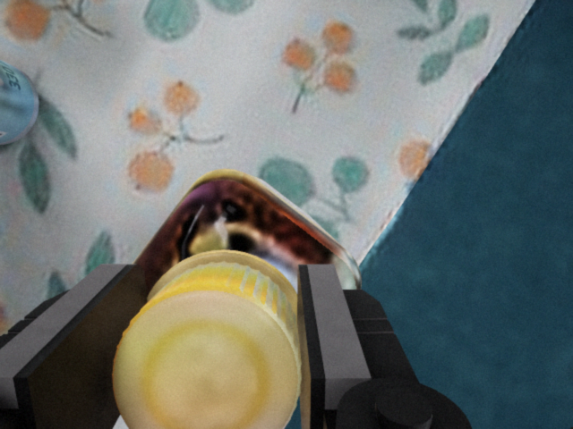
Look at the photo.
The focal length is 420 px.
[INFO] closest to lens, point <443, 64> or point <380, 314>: Point <380, 314>.
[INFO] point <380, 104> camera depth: 26 cm.
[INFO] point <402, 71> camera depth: 26 cm.
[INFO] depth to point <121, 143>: 26 cm.
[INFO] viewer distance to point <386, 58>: 26 cm.
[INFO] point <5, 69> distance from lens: 24 cm.
